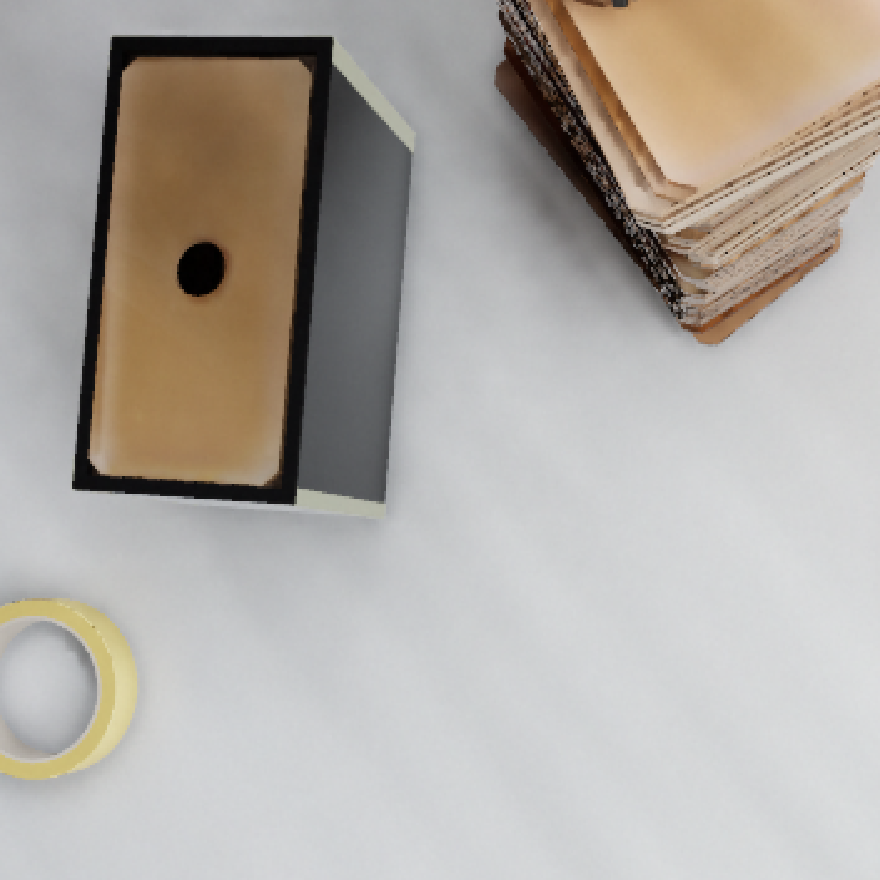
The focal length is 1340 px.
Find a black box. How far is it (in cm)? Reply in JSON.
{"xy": [342, 357], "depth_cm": 64.2}
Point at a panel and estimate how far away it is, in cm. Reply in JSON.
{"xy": [188, 377], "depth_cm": 60.6}
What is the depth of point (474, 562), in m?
0.715
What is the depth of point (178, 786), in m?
0.739
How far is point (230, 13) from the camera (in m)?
0.754
